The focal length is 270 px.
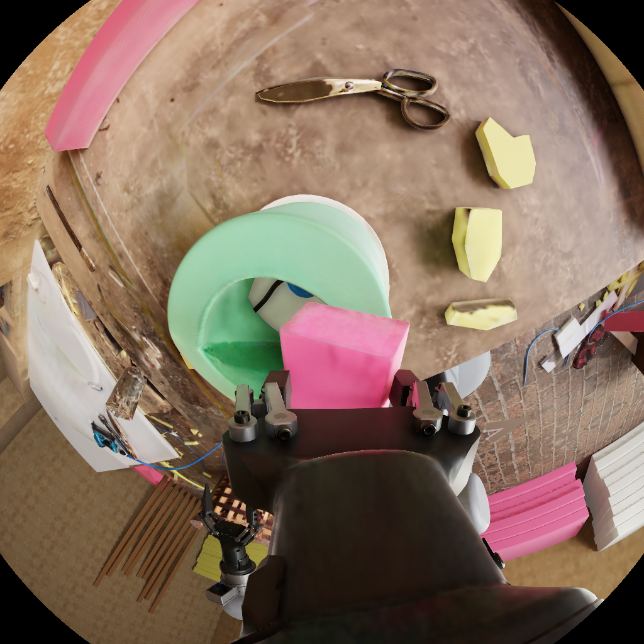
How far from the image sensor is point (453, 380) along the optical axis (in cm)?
89.6

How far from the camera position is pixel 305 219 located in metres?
0.179

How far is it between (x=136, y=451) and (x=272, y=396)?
115.6 cm

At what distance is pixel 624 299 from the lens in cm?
81.6

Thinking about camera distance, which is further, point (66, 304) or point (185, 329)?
point (66, 304)

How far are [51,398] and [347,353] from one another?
199.9cm

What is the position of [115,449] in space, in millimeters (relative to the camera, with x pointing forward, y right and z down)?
(855, -894, 551)

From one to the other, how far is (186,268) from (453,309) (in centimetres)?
33.0

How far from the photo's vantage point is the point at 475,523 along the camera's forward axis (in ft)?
1.167

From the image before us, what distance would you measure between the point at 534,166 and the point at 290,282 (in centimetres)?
32.9

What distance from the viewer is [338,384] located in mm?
156

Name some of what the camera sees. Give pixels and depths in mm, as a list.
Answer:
- yellow foam scrap (516, 165): 232 mm
- pink foam strip (76, 137): 272 mm
- mottled cylinder (129, 392): 540 mm
- scissors (305, 88): 248 mm
- blue staple gun (100, 438): 862 mm

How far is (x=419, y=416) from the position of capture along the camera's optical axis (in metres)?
0.086

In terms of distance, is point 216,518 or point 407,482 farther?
point 216,518

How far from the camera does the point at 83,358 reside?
0.651 metres

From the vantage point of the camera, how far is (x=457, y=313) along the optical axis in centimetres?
33.9

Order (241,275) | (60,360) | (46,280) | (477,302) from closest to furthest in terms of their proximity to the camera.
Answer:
(241,275) → (477,302) → (46,280) → (60,360)

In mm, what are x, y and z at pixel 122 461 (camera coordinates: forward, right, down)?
(998, -1011, 705)
